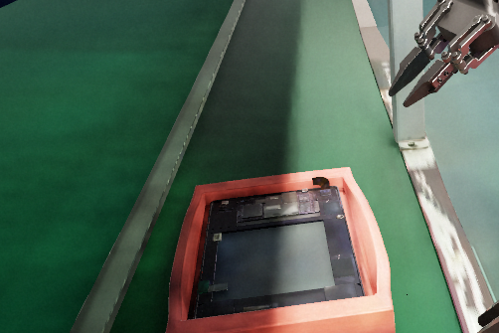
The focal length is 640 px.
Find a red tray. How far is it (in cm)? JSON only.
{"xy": [301, 326], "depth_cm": 58.0}
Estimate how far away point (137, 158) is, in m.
1.024
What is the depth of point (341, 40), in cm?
160.5
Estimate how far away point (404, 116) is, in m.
0.960
